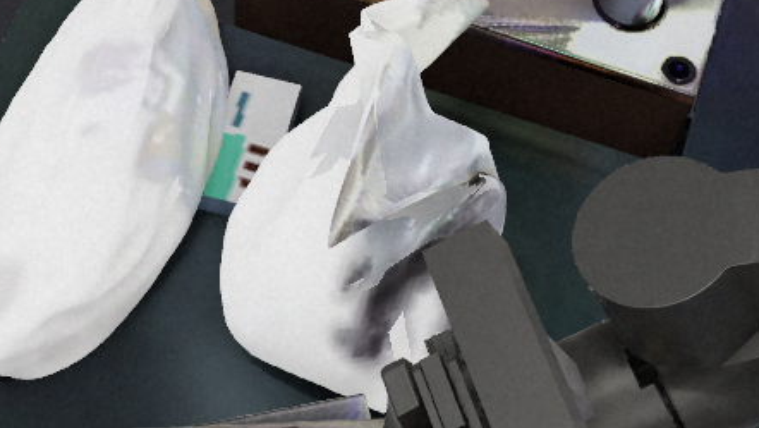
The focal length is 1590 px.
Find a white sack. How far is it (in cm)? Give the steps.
Pixel: (95, 212)
Endpoints: (1, 120), (192, 220)
Span in the image = √((192 - 1)² + (220 - 120)²) = 216 px
Actual span ≈ 13.4 cm
Distance from the camera = focal length · actual span / span in the image = 1590 · 13.4 / 216 = 98.6 cm
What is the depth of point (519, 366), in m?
0.514
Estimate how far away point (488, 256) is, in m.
0.534
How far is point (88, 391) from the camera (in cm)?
91.5
